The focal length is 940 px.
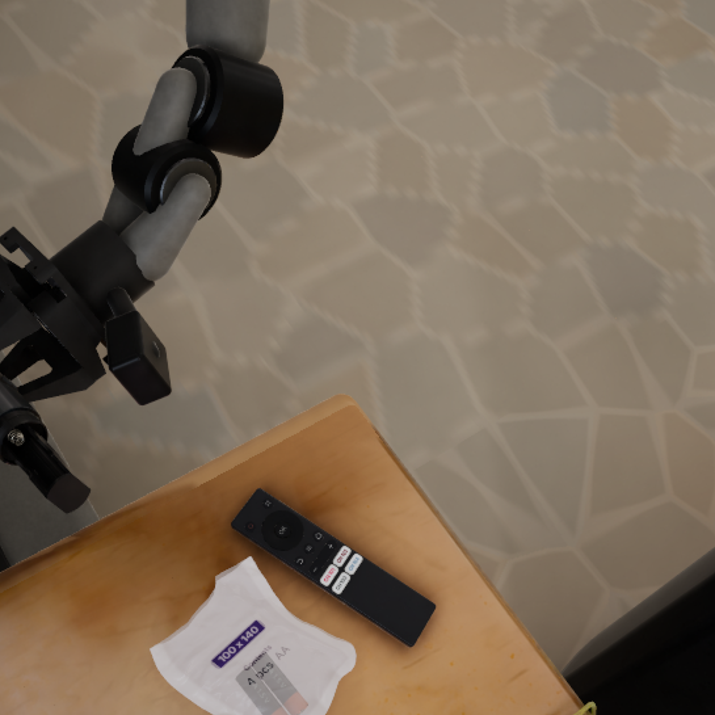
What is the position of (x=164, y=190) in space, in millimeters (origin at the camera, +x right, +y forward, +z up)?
(-122, 595, 105)

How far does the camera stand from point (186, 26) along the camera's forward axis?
615 millimetres

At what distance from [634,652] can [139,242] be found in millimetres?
832

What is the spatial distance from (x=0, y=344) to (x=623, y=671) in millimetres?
889

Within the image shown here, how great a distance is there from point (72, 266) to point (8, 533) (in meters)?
0.847

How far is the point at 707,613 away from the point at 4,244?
2.546 ft

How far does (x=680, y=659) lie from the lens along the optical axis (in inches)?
41.05

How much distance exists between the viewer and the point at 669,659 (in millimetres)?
1060

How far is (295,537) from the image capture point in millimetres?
749

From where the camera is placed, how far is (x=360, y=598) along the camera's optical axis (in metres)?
0.732

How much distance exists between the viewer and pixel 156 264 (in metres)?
0.614

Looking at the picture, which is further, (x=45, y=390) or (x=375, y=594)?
(x=375, y=594)

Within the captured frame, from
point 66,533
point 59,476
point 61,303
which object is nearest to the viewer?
point 59,476

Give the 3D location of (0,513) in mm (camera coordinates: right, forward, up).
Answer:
(-508, 1339, -222)

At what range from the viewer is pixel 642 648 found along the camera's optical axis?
1.117 metres

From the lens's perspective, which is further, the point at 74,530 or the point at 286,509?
the point at 74,530

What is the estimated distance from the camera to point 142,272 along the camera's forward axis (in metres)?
0.615

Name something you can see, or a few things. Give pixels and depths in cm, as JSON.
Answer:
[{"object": "black remote control", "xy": [303, 543], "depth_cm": 74.8}, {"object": "white plastic bag", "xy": [221, 653], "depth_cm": 69.1}]
